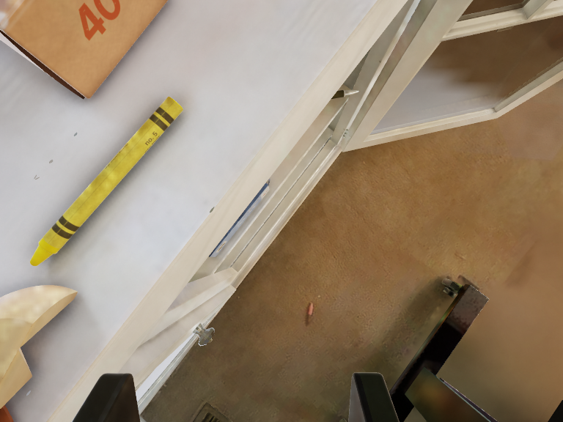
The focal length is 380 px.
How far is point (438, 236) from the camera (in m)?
1.25
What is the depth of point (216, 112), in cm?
16.8
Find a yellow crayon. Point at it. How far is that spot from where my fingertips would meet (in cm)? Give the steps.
Where the fingertips would meet: at (246, 393), depth ≈ 10.1 cm
Yellow crayon: at (75, 221), depth ≈ 15.5 cm
Forward = object depth − fingertip depth = 15.5 − 10.1 = 5.4 cm
Right of the fingertips ≈ -7.5 cm
Down from the fingertips ≈ -4.4 cm
Total distance = √(forward² + right² + down²) = √(5.4² + (-7.5)² + (-4.4)²) = 10.2 cm
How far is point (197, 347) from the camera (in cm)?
120.8
